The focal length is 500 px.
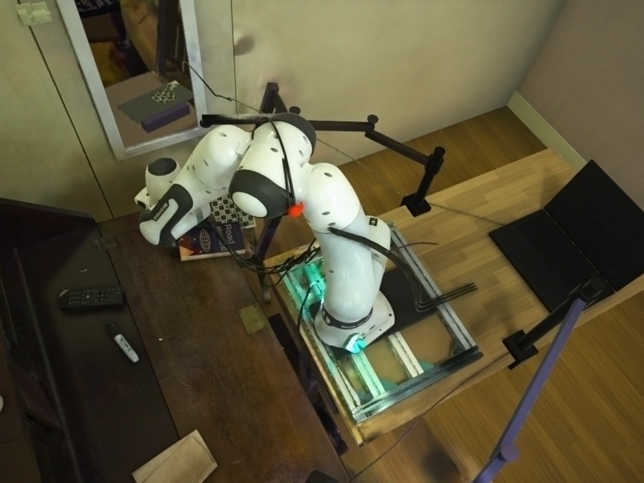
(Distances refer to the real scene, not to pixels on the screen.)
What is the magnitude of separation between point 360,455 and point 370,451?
45 mm

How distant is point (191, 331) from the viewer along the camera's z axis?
136.4 centimetres

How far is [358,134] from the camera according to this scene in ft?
8.59

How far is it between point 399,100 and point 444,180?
0.54m

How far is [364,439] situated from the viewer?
1.31 m

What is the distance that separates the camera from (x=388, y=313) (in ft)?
4.71

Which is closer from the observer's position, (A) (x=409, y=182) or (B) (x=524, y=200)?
(B) (x=524, y=200)

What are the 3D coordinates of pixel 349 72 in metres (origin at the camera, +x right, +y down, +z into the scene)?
(0.120, -0.742, 2.195)

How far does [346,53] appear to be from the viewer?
2092 millimetres

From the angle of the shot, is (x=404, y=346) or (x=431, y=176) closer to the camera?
(x=404, y=346)

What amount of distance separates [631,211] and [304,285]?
1.01m

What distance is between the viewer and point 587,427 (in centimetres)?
215.0

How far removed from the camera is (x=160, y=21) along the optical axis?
1551mm

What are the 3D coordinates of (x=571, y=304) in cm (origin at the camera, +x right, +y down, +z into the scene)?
(59.4, 14.9, 119.3)

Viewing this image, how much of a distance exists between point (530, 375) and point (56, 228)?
6.509 feet

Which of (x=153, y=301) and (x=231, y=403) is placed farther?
(x=153, y=301)

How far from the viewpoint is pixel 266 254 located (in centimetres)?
242.6
